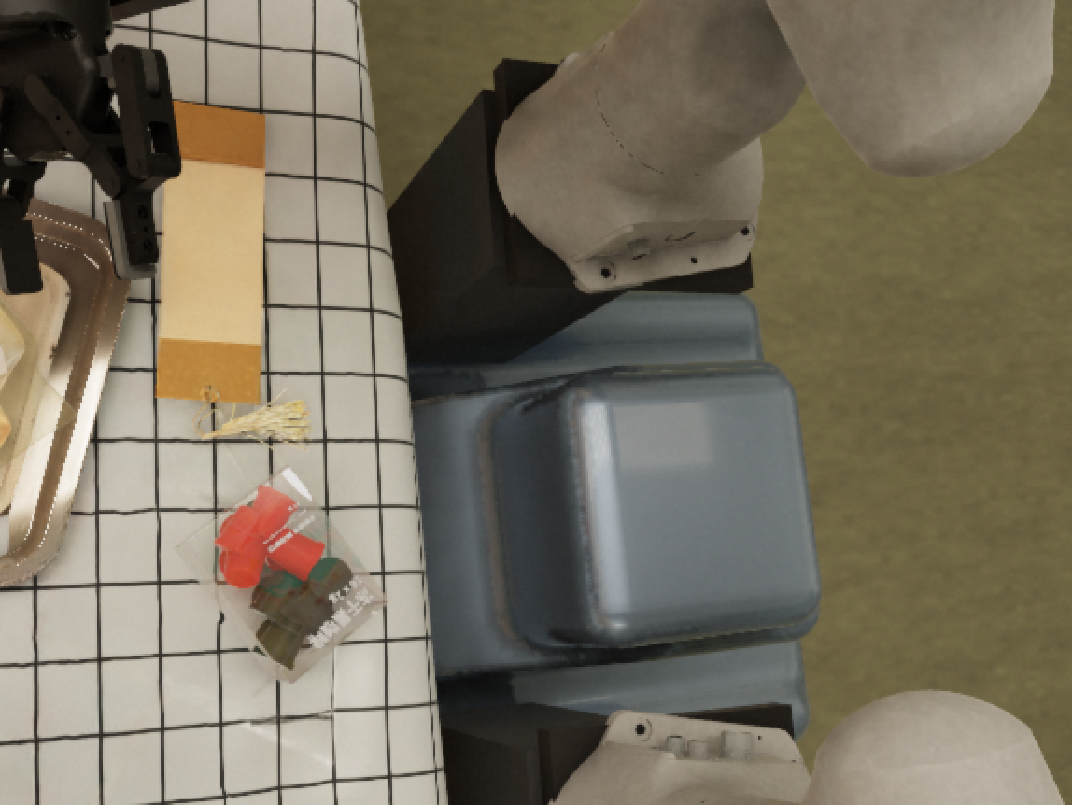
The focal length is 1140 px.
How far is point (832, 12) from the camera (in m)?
0.533
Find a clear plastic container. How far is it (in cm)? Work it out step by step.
Pixel: (316, 585)
Edges: (231, 506), (336, 647)
Span in pixels = √((336 - 231)² + (647 - 506)²) = 176 px
Real span ≈ 10.8 cm
Distance from the camera = focal length · real span / span in pixels = 1140 · 10.8 / 176 = 70.0 cm
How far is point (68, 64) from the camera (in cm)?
53.4
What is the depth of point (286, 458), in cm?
78.8
